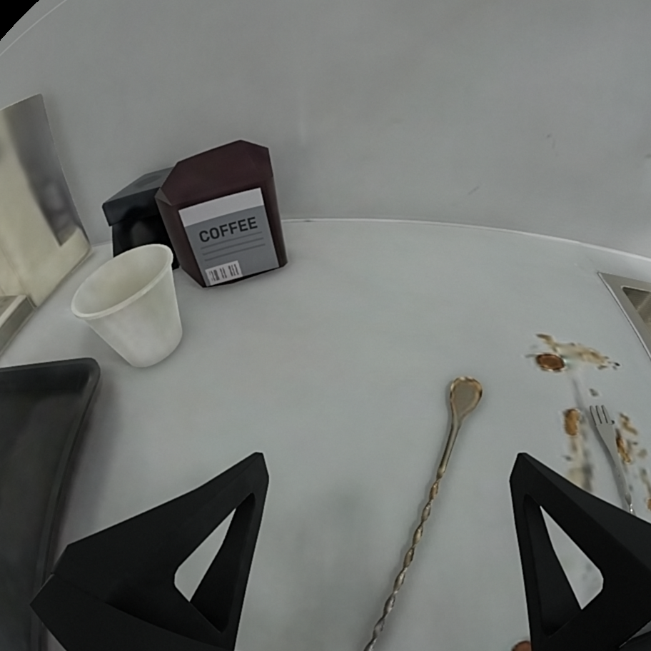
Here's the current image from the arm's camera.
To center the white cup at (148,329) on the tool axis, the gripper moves 17.8 cm left and 0.9 cm up.
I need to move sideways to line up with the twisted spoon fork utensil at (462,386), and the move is 4.9 cm right.
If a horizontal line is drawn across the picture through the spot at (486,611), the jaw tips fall above it.
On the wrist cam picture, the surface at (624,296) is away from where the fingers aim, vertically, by 1.0 cm up.
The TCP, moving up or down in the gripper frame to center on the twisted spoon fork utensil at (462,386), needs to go 3.3 cm down.
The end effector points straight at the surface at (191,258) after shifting 19.0 cm left and 4.4 cm up.
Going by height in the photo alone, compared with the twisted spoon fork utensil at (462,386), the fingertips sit lower.
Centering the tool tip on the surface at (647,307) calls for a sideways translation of 34.0 cm right.
